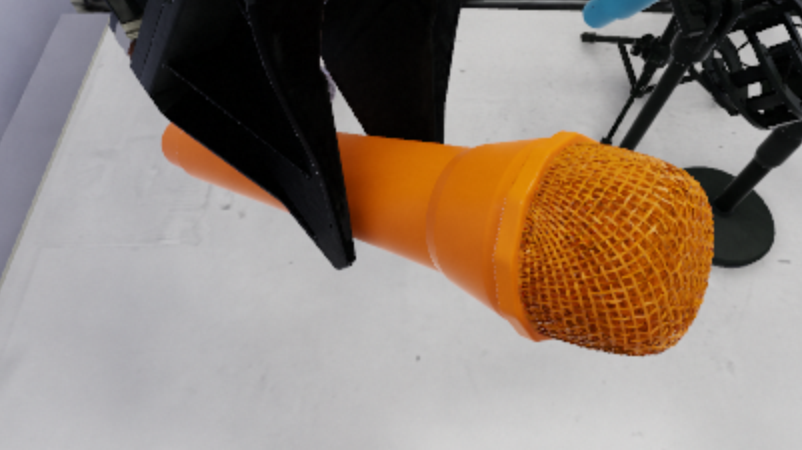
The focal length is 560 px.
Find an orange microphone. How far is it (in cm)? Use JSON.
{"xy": [633, 231], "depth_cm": 10.8}
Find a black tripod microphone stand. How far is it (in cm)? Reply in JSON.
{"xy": [653, 61], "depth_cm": 56.8}
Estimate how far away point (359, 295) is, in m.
0.493
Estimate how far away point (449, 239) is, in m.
0.135
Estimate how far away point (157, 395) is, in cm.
43.9
